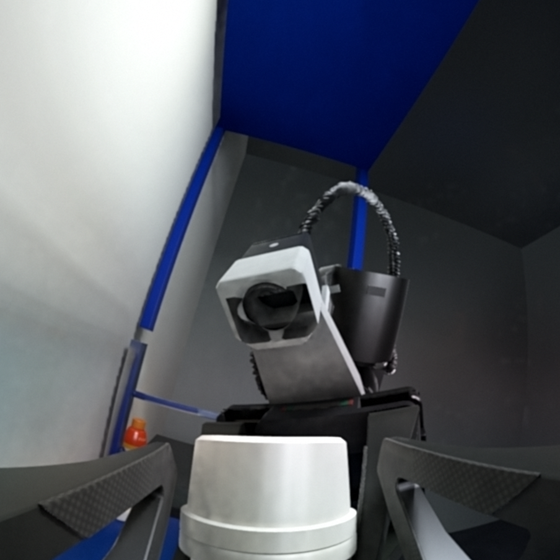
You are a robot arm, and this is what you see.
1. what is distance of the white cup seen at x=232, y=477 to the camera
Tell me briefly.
About 6.5 cm from the camera.
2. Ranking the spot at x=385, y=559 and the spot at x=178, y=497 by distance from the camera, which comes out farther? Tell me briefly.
The spot at x=178, y=497.
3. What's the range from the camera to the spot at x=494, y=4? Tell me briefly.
That's 85.2 cm.
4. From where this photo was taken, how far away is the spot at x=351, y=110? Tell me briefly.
Roughly 78.5 cm.
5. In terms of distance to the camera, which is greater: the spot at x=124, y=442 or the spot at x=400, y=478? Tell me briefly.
The spot at x=124, y=442 is deeper.
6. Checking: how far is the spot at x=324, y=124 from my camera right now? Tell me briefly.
The depth is 85.7 cm.
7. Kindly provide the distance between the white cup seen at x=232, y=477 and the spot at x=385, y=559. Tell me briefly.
About 6.9 cm, straight-line.
